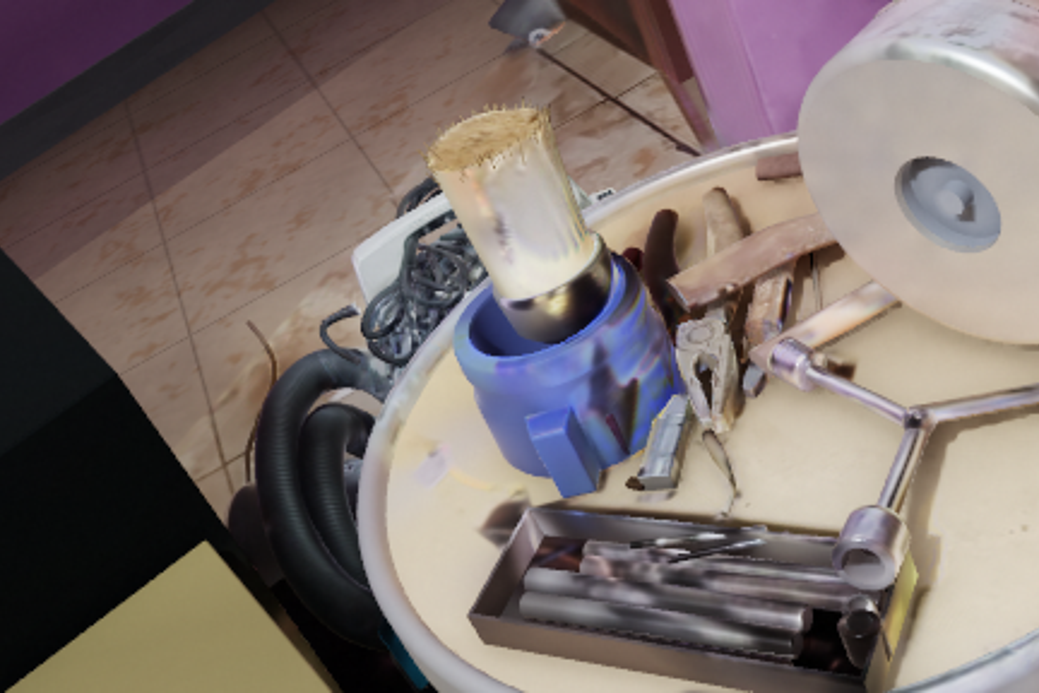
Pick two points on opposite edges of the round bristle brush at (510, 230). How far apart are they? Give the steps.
Physical span: about 4.8 cm
Edges: (474, 250), (574, 197)
Span in the image = sqrt((574 - 474)^2 + (250 - 197)^2) = 113 px
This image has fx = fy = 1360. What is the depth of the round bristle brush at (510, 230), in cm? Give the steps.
Depth = focal length * physical span / span in the image = 1360 * 4.8 / 113 = 57.8 cm
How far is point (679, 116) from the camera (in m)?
2.085
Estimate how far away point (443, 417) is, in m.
0.692
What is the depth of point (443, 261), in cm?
135.6
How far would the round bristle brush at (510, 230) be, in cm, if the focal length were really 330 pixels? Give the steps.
Depth = focal length * physical span / span in the image = 330 * 4.8 / 113 = 14.0 cm
